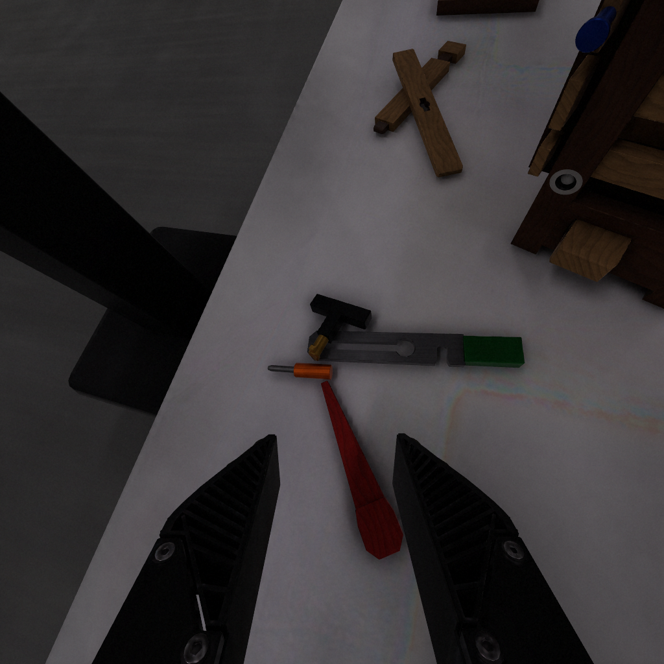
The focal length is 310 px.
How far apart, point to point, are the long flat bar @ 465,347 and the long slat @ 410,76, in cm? roughly 28.2 centimeters
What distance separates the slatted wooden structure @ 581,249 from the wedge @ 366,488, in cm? roughly 18.8 centimeters
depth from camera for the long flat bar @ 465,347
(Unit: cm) roughly 20.0 centimeters
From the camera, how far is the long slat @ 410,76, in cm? roughly 30.4 centimeters
